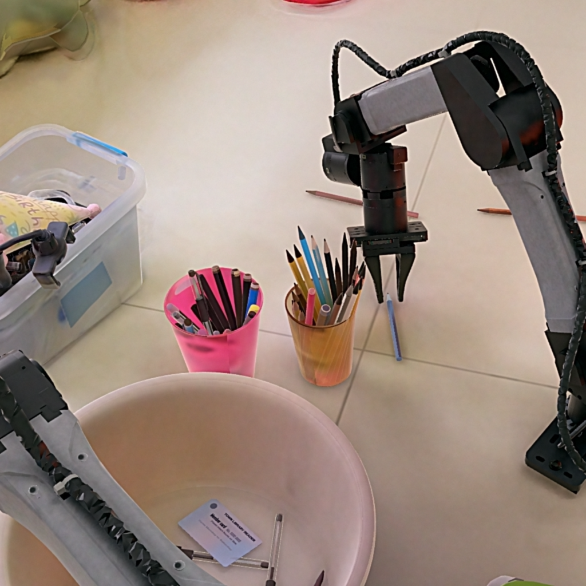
Q1. What's the range from the camera to the black phone holder at x=45, y=240 (mm)?
A1. 1093

Q2. Tell me the distance between the camera and the light brown pencil cup at x=334, y=353. [mm]
A2. 1213

Q3. Of the light blue card at x=214, y=518 and the spot at x=376, y=270, which has the smaller depth?
A3. light blue card at x=214, y=518

Q4. Camera distance of the bright blue pencil at x=312, y=266 (mm)?
A4. 1212

Q5. Would you say the spot at x=307, y=432 or the spot at x=3, y=387 is farther from the camera?
A5. spot at x=307, y=432

Q6. Are the camera and the spot at x=165, y=392 separated by more than 2000 mm? (yes/no)
A6. no

Q7. Measure how far the light brown pencil cup at x=334, y=353 and the light blue card at x=214, y=518 are from each other. [mm]
A7. 242

Q8. What's the distance to the spot at x=567, y=412 from the camera position (mm)?
A8. 1174

